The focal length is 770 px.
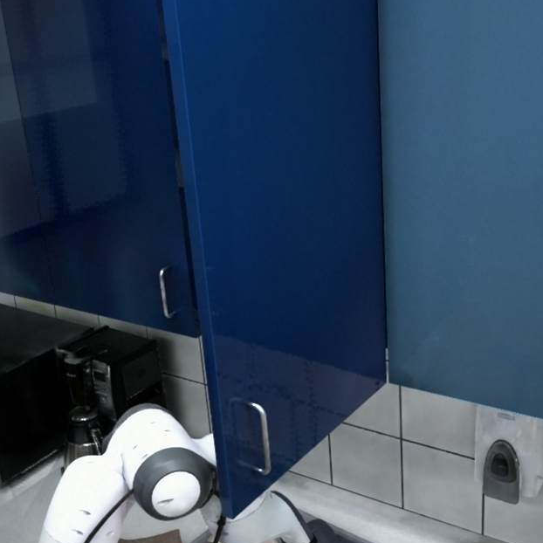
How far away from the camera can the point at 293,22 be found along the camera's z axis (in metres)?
0.981

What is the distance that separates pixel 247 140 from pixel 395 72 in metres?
0.335

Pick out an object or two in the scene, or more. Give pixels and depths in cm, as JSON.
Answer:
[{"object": "dispenser lever", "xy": [498, 472], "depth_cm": 159.0}, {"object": "cupboard door", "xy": [291, 223], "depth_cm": 104.4}]

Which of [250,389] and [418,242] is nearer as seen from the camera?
[250,389]

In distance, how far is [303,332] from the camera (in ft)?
3.639

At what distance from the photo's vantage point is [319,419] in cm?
118.5

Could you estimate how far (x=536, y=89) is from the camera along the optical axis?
1.049m

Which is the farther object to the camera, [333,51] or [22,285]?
[22,285]

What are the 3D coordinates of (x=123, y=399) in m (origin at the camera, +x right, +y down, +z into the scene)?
(-0.393, 0.340, 2.037)

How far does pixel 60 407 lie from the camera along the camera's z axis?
7.350ft

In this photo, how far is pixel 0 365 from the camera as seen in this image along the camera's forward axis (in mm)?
2105

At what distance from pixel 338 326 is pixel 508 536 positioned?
890 millimetres

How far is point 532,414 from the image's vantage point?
3.985 ft

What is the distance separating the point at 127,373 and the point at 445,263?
1.088m

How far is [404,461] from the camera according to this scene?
1861mm

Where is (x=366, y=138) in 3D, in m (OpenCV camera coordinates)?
(0.145, -0.204, 1.172)

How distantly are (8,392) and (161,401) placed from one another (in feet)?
1.363

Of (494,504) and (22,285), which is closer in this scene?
(494,504)
